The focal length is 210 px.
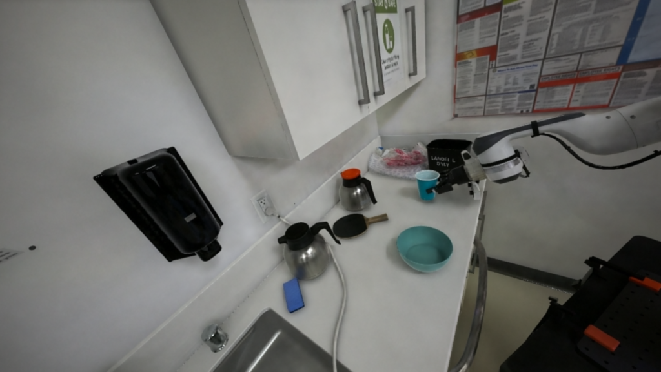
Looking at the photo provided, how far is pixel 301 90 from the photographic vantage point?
44.3cm

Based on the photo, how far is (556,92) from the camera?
867 millimetres

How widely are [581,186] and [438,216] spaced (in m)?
0.748

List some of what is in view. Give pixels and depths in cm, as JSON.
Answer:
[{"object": "steel coffee pot", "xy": [305, 263], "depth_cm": 70.8}, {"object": "ping pong paddle", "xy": [358, 227], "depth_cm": 91.3}, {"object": "teal bowl", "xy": [424, 253], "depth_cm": 73.4}, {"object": "cabinet door", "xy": [294, 50], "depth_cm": 41.6}]

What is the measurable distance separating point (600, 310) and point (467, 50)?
3.378 ft

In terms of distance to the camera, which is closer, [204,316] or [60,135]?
[60,135]

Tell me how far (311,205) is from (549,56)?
1.139 m

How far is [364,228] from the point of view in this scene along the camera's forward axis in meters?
0.896

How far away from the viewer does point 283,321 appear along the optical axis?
2.295ft

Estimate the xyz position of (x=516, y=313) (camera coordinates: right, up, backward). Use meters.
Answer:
(1.101, -0.756, -1.242)

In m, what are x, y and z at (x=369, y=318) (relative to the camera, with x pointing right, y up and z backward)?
(0.112, -0.379, -0.598)

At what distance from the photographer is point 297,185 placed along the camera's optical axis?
90.6cm

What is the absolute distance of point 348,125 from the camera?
23.38 inches

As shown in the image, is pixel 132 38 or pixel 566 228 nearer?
pixel 132 38

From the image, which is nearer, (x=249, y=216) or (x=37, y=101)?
(x=37, y=101)

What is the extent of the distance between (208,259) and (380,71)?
2.377ft

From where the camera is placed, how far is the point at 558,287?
4.220 ft

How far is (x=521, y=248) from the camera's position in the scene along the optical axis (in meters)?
1.297
